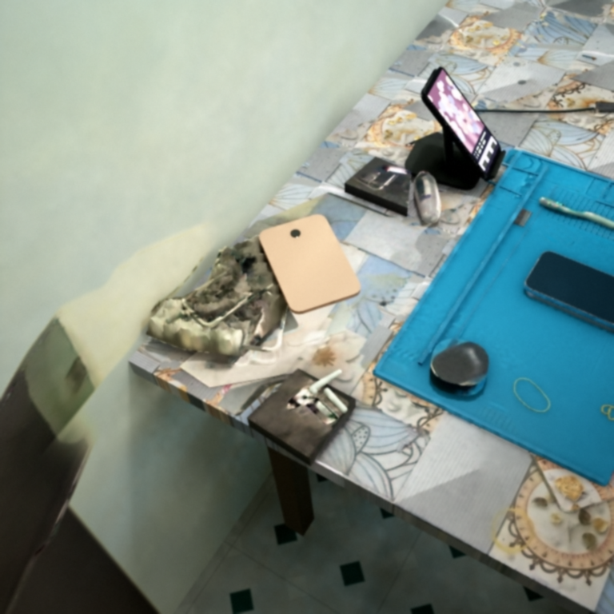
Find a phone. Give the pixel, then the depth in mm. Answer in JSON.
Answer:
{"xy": [484, 162], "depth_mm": 1030}

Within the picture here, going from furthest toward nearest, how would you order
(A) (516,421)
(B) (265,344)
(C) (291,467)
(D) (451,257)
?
(C) (291,467) > (D) (451,257) > (B) (265,344) > (A) (516,421)

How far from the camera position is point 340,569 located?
1463mm

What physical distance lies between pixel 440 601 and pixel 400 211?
82.0 cm

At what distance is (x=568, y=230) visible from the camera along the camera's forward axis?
1.007 m

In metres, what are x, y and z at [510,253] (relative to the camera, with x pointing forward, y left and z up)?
(0.986, -0.280, 0.073)

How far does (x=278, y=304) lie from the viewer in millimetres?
917

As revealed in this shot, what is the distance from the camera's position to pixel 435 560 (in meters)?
1.462

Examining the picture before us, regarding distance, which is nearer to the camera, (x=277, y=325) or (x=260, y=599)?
(x=277, y=325)

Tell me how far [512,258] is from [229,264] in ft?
1.267

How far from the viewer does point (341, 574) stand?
1457 millimetres

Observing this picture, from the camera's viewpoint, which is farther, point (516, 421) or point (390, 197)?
point (390, 197)

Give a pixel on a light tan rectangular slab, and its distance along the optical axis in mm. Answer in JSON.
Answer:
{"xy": [297, 249], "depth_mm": 935}

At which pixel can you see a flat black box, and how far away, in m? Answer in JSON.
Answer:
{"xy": [387, 190], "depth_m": 1.054}

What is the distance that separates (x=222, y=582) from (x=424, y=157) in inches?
36.92

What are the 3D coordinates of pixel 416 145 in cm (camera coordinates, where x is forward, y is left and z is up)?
(112.2, -17.2, 25.4)

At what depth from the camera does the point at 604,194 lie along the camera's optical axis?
104.5 cm

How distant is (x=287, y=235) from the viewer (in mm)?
950

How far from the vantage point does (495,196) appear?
105.6cm

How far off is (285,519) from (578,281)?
0.831 metres
